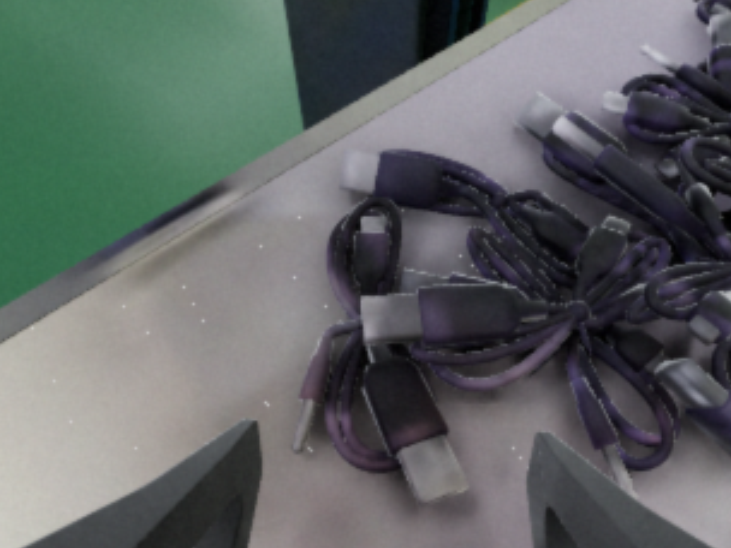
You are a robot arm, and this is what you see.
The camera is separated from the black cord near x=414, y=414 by 0.4 ft.
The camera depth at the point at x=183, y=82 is 4.5 ft.
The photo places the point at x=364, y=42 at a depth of 1.3 ft.
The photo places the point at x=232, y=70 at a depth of 4.6 ft.
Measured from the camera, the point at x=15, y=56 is 4.7 ft away.
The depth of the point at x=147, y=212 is 3.8 ft.
